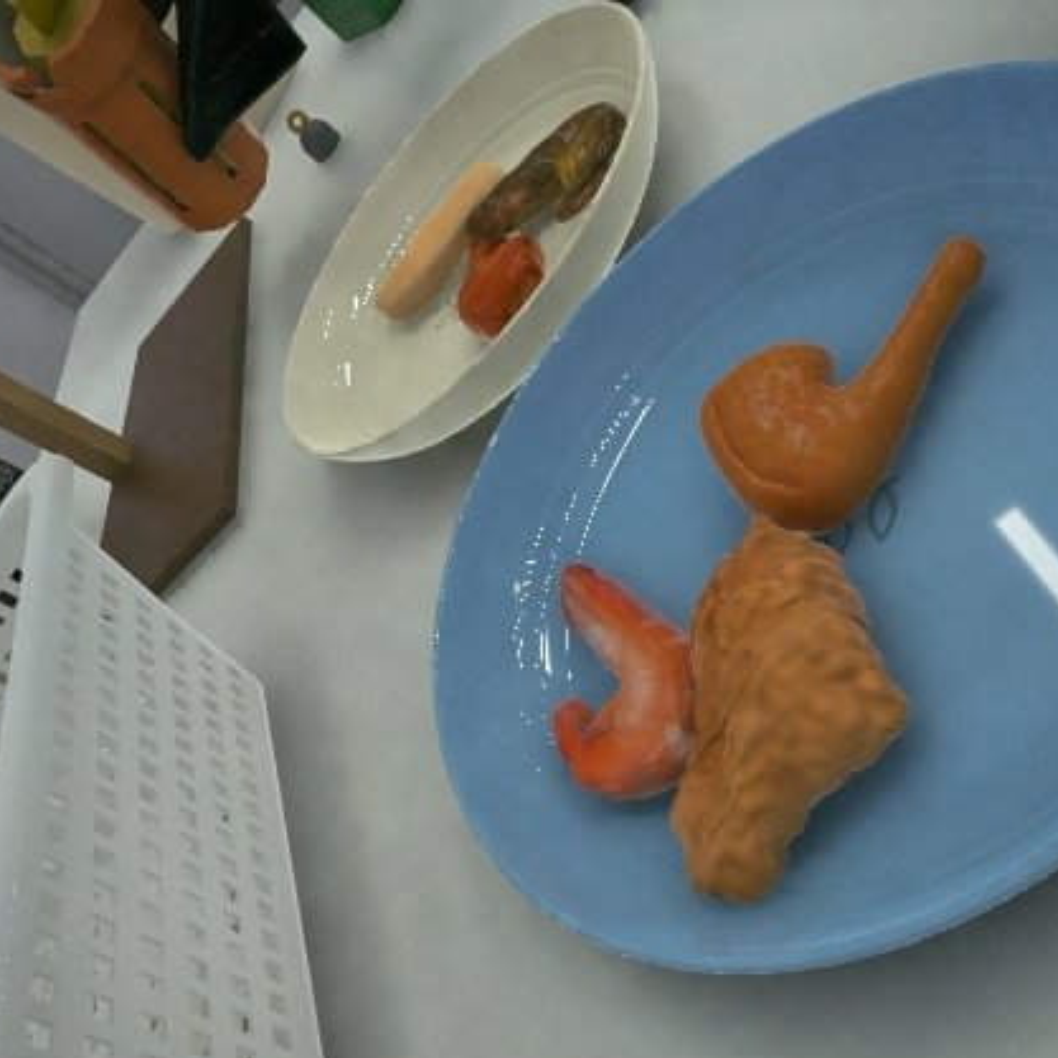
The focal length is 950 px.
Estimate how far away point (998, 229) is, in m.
0.21
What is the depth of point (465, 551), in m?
0.27
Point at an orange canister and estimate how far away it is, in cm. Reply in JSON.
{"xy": [100, 125], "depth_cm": 45.7}
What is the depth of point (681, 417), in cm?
26.7
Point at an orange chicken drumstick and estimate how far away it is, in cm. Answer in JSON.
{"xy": [825, 460], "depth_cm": 20.2}
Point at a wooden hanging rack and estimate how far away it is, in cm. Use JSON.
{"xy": [191, 369], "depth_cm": 61.2}
